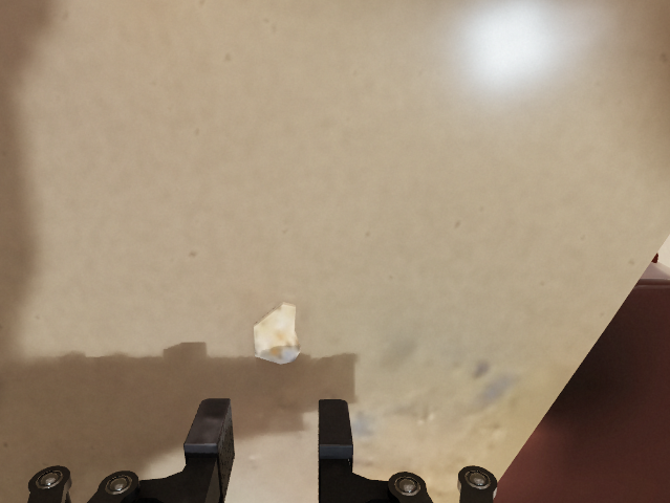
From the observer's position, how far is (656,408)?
0.548 metres

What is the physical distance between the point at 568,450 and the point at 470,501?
0.549 meters

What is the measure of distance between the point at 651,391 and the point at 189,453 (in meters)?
0.575

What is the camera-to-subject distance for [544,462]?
56.7 centimetres

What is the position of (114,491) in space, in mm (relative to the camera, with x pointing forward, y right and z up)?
(96, -43, -47)

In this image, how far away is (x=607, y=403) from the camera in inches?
21.46

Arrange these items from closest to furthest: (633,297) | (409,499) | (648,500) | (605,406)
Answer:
(409,499) → (633,297) → (605,406) → (648,500)

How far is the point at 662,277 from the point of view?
53.1cm

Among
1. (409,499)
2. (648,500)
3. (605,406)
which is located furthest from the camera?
(648,500)

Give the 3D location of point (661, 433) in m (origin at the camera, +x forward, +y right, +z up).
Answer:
(0.558, 0.355, -0.199)

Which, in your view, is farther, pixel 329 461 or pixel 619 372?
pixel 619 372

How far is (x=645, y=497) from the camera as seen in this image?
0.585 m

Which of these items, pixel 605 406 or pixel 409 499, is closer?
pixel 409 499

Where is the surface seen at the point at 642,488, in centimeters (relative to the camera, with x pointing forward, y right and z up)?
(58.1, 35.0, -27.1)

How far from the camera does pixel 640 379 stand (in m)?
0.537

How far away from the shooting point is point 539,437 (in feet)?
1.826

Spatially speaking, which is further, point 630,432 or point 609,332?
point 630,432

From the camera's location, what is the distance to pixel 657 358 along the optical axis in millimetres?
529

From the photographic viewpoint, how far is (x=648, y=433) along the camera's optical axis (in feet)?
1.830

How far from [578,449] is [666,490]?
4.90 inches

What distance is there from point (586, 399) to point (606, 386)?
25 millimetres

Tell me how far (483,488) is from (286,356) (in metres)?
0.079

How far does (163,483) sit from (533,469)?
1.866ft
